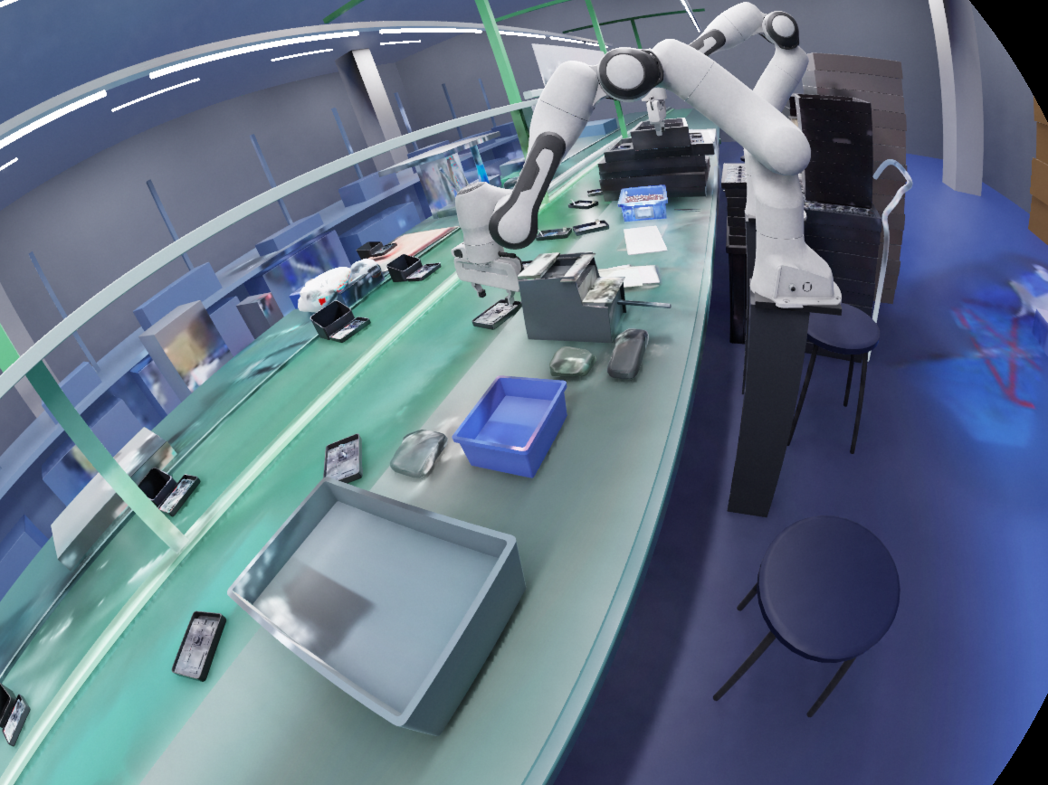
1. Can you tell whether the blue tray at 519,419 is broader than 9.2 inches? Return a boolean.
false
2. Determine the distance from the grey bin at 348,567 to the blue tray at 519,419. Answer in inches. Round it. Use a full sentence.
The grey bin at 348,567 and the blue tray at 519,419 sit about 14 inches from each other.
